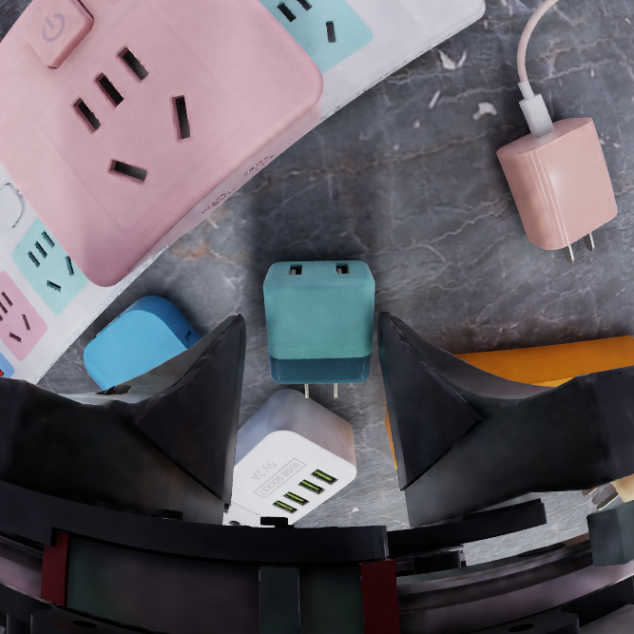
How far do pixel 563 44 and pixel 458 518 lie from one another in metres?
0.185

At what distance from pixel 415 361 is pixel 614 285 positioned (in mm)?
151

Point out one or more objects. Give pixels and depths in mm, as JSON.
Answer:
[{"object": "pink cube socket adapter", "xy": [162, 110], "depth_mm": 55}, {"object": "small pink charger plug", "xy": [550, 171], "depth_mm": 116}, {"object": "teal cube plug", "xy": [314, 322], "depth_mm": 142}]

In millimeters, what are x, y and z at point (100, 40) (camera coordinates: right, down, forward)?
(-39, -48, 48)

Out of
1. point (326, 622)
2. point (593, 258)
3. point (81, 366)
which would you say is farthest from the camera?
point (81, 366)

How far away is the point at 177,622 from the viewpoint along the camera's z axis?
0.023 metres

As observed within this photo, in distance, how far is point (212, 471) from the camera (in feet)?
0.329

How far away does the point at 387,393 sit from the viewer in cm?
13.5

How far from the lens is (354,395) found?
0.188m

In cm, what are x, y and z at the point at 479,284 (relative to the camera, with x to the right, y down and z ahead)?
(7.3, -1.4, 16.4)

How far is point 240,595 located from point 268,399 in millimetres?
164

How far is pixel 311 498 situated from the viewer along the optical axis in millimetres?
178

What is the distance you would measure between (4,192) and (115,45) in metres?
0.110

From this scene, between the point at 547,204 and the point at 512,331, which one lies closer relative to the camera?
the point at 547,204

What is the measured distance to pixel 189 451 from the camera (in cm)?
8.4

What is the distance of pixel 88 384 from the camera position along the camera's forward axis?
18.8 cm

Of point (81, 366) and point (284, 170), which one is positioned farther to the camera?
point (81, 366)

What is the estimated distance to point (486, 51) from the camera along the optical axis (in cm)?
12.0
